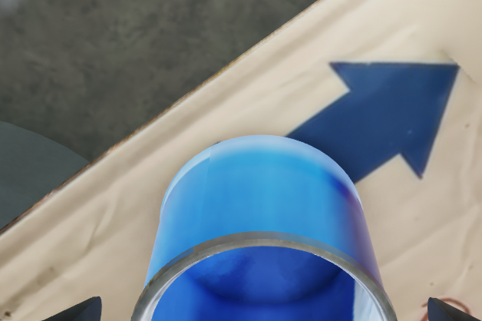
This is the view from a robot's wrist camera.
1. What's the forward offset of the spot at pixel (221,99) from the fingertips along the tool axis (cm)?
1.7 centimetres
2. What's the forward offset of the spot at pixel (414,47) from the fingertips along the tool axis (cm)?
1.4 centimetres
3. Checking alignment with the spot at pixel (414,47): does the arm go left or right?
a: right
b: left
a: right
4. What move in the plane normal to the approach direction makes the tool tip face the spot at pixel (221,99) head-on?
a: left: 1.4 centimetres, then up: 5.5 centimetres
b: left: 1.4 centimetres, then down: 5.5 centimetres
a: left: 1.4 centimetres, then up: 5.5 centimetres
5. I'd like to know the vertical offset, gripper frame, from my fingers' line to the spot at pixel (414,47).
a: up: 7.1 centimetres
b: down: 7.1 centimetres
a: up: 7.1 centimetres
